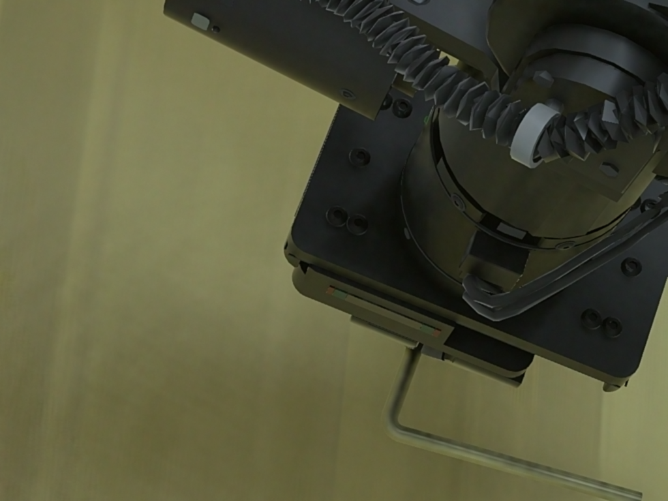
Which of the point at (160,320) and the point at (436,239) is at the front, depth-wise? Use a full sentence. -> In the depth comparison of the point at (160,320) and the point at (436,239), the closer one is the point at (436,239).
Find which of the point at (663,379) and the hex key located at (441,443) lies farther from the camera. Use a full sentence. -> Checking the point at (663,379) against the hex key located at (441,443), the farther from the camera turns out to be the point at (663,379).
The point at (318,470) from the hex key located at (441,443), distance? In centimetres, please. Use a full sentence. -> The segment joining the point at (318,470) and the hex key located at (441,443) has a length of 8.8 cm.
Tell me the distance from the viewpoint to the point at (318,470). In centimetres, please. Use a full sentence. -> In camera coordinates, the point at (318,470) has a depth of 81.5 cm.
